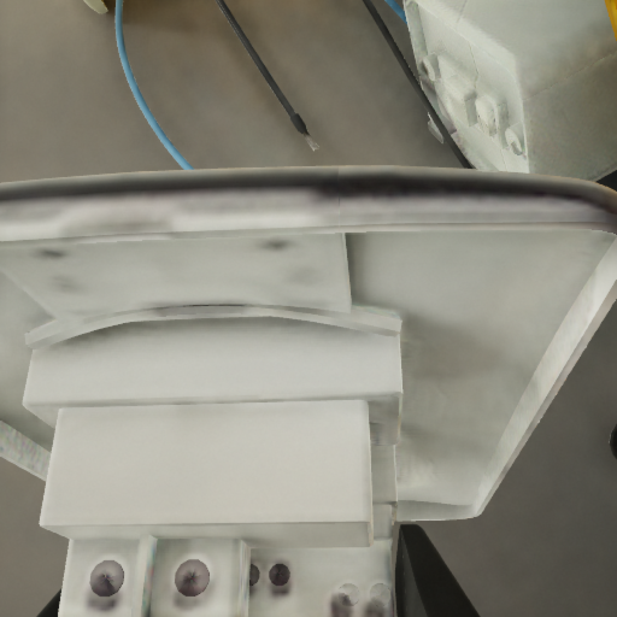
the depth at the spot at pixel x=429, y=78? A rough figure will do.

Roughly 11 in.

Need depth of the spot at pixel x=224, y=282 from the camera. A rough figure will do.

Roughly 3 in.

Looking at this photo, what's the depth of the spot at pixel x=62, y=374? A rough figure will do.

Roughly 3 in.

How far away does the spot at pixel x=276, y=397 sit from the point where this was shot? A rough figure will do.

Roughly 3 in.

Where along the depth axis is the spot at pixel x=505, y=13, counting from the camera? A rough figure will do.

Roughly 9 in.

